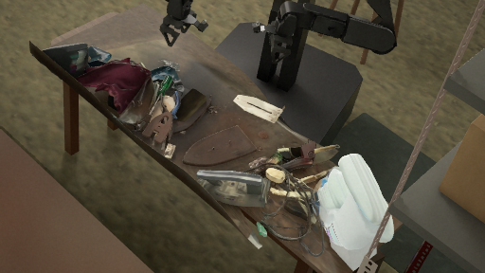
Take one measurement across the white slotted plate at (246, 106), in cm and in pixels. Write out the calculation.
Real span ≈ 17.0 cm
Edges: (233, 100), (280, 115)
Span in pixels = √((280 - 233)² + (115 - 100)²) = 49 px
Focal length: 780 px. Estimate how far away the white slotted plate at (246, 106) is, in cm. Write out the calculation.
Distance from the camera = focal length · real span / span in pixels = 780 · 17.0 / 49 = 270.6 cm
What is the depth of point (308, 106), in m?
3.142
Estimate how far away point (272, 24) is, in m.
2.636
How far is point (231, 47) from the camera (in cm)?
332.9
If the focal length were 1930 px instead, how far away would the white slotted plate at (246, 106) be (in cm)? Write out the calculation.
Distance from the camera = focal length · real span / span in pixels = 1930 · 17.0 / 49 = 669.6 cm
